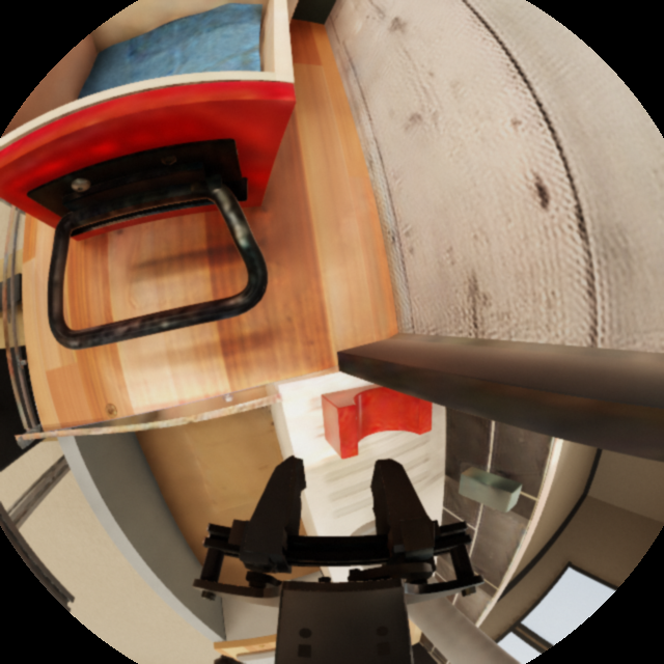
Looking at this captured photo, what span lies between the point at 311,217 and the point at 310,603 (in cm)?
16.9

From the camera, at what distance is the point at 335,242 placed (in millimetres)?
153

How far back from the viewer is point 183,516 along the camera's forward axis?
215 millimetres

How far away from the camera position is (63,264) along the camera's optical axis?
0.069 m

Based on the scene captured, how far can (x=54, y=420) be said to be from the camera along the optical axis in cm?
9.2

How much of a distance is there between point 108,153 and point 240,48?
0.089 meters

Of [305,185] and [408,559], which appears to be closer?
[408,559]

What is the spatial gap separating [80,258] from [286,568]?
18.4 centimetres

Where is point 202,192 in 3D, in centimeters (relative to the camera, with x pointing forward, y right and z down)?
(8.6, -5.1, -5.5)

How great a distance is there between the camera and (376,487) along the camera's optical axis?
10.3 cm

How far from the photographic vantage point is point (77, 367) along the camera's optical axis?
10.1cm

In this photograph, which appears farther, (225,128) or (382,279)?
(382,279)

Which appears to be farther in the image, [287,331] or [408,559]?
[287,331]

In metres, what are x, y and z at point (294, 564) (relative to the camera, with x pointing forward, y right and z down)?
(0.070, -0.014, 0.086)

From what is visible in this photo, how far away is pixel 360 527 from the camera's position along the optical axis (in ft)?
0.551

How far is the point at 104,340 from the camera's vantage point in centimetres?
7.9
